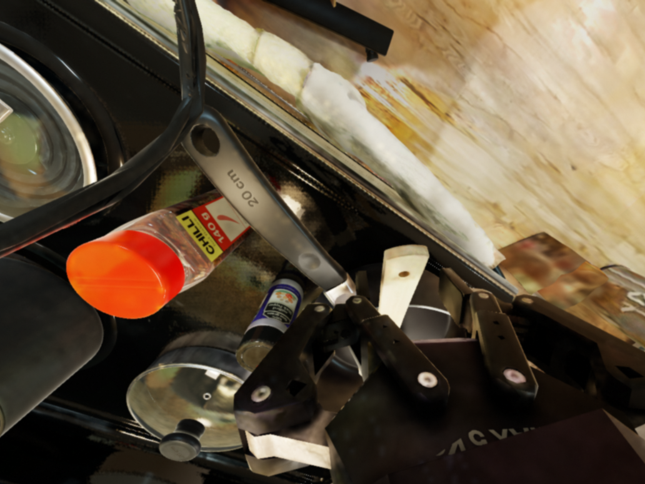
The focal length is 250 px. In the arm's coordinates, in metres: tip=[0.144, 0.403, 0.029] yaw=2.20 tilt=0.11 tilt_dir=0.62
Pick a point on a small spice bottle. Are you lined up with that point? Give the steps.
Small spice bottle: at (285, 301)
Where the gripper would land: (400, 278)
Gap right in the image ≈ -0.113 m
Gap up in the image ≈ -0.076 m
Image right, in the arm's axes = (cos(yaw), sin(yaw)) = (cos(2.20), sin(2.20)) = (-0.589, 0.808)
Image up, in the arm's axes = (-sin(yaw), cos(yaw)) = (-0.808, -0.589)
Move = gap right · image right + gap up · image up = -0.113 · (-0.589, 0.808) + (-0.076) · (-0.808, -0.589) = (0.128, -0.047) m
Goal = tip + move = (0.144, 0.403) + (0.128, -0.047) = (0.272, 0.356) m
Distance to move = √(0.128² + (-0.047)²) = 0.136 m
Lined up (within 0.02 m)? 0.136 ≥ 0.02, so no
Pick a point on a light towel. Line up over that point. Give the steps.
Light towel: at (349, 134)
Where the gripper would land: (400, 278)
Gap right in the image ≈ -0.034 m
Gap up in the image ≈ 0.098 m
Image right, in the arm's axes = (cos(yaw), sin(yaw)) = (cos(2.20), sin(2.20)) = (-0.589, 0.808)
Image up, in the arm's axes = (-sin(yaw), cos(yaw)) = (-0.808, -0.589)
Move = gap right · image right + gap up · image up = -0.034 · (-0.589, 0.808) + 0.098 · (-0.808, -0.589) = (-0.059, -0.085) m
Goal = tip + move = (0.144, 0.403) + (-0.059, -0.085) = (0.085, 0.318) m
Distance to move = √((-0.059)² + (-0.085)²) = 0.103 m
Lined up before moving (within 0.02 m)? 0.103 ≥ 0.02, so no
